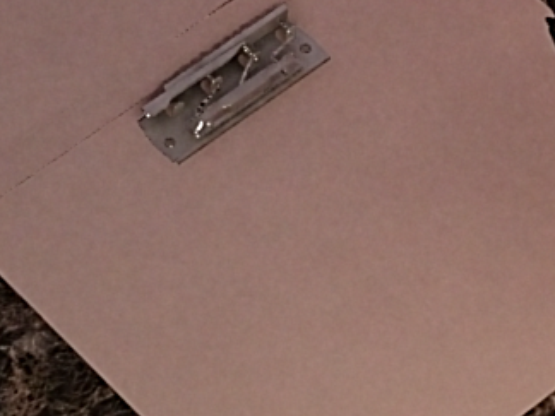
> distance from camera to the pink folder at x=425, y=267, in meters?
about 2.24 m
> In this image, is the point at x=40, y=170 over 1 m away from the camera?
yes
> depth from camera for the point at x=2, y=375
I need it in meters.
about 2.25 m
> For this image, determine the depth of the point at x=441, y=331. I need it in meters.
about 2.22 m
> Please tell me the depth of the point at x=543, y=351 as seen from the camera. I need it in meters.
about 2.22 m
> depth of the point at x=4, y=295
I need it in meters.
about 2.27 m
